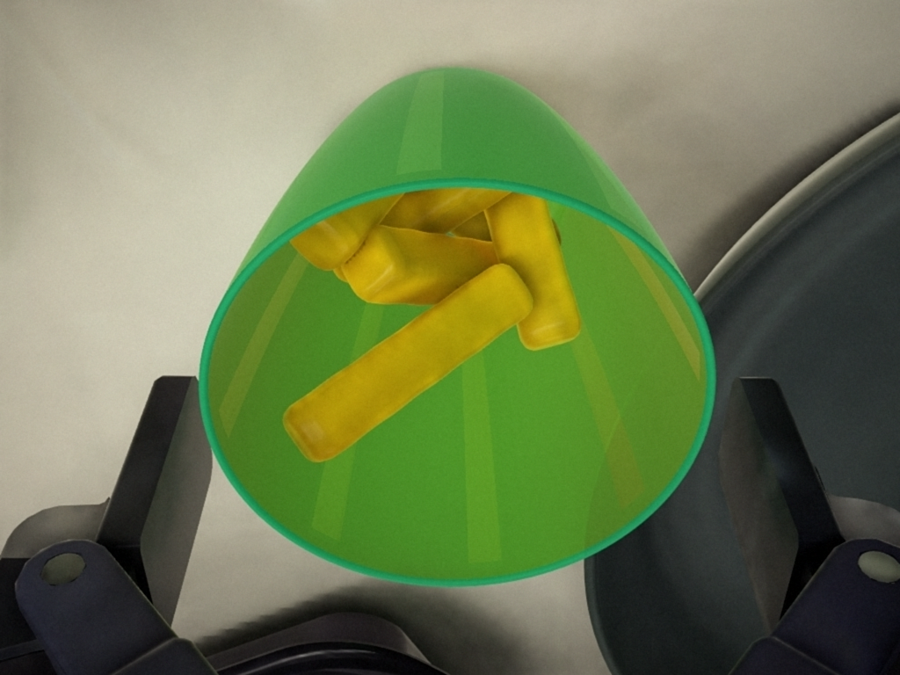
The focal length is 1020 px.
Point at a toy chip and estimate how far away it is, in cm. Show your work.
Position in the image: (472, 312)
Opposite edges: (295, 443), (523, 282)
Span in pixels = sqrt((523 - 295)^2 + (443 - 282)^2) = 279 px
Actual span: about 5.0 cm
Distance = focal length * actual span / span in pixels = 1020 * 5.0 / 279 = 18.3 cm
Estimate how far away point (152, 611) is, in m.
0.12
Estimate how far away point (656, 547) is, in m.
0.27
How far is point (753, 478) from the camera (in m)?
0.15
